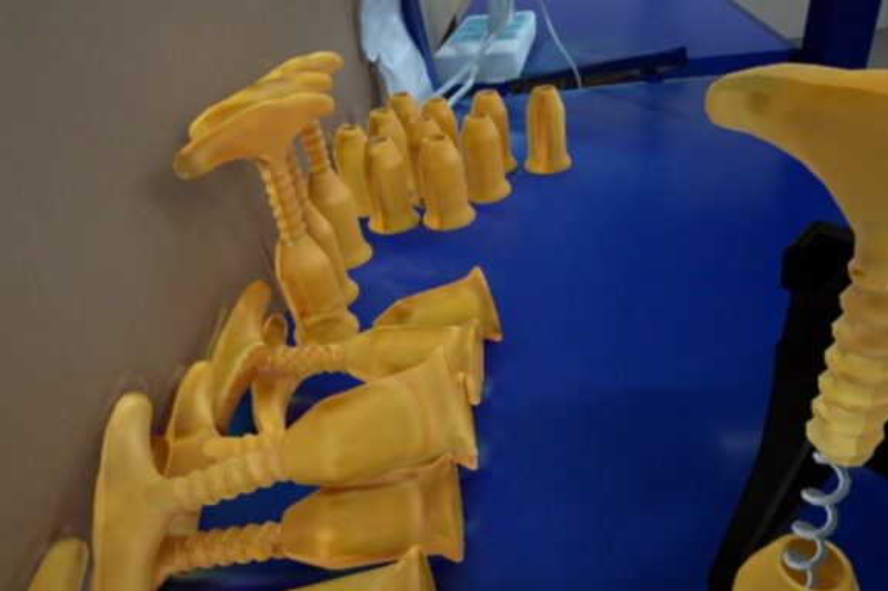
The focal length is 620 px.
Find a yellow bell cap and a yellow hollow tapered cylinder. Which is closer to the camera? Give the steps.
Yellow bell cap: pixel (542, 143), depth: about 43.1 cm
Yellow hollow tapered cylinder: pixel (436, 146), depth: about 36.2 cm
Comparison: 36.2 < 43.1
Closer to the camera: yellow hollow tapered cylinder
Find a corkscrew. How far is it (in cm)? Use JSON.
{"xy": [270, 142], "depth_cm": 24.6}
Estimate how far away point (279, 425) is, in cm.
24.2
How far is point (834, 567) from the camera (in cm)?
13.1
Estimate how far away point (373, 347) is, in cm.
24.5
